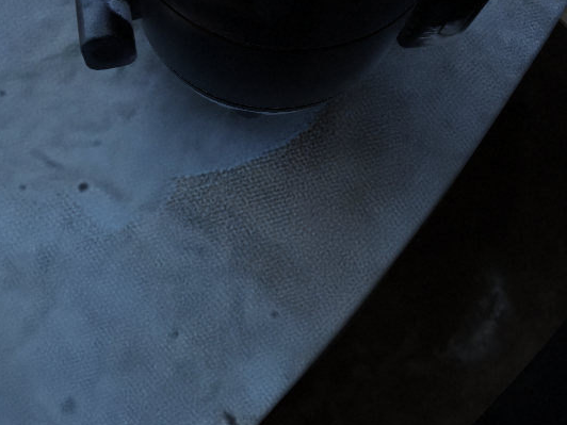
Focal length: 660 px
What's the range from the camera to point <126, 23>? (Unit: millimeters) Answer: 214
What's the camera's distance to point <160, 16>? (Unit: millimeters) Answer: 213
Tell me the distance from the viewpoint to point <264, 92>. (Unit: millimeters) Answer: 235
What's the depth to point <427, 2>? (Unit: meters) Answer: 0.216
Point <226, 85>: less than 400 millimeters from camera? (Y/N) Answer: Y
